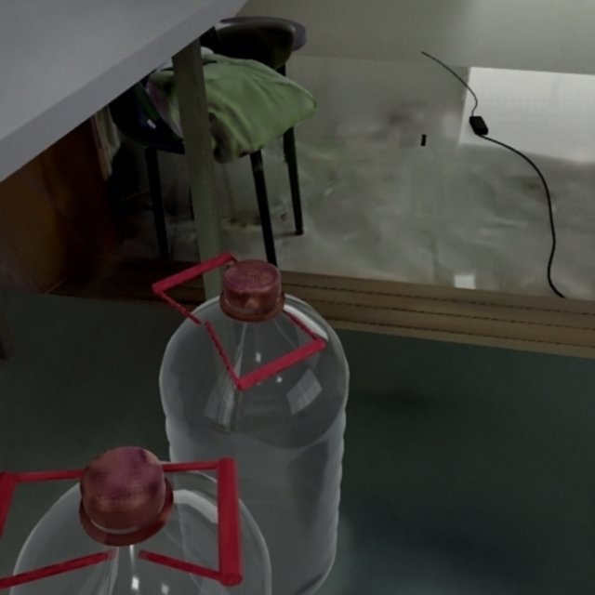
Between the surface at [59, 257] and the surface at [26, 277], what's the distance in metres? Return JSON. Answer: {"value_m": 0.16}
If you measured from the camera, would the surface at [258, 375] or the surface at [26, 277] be closer? Return JSON. Answer: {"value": "surface at [258, 375]"}
From the camera's point of view, is the surface at [209, 22] more than 0.9 m away? Return JSON. Answer: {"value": false}
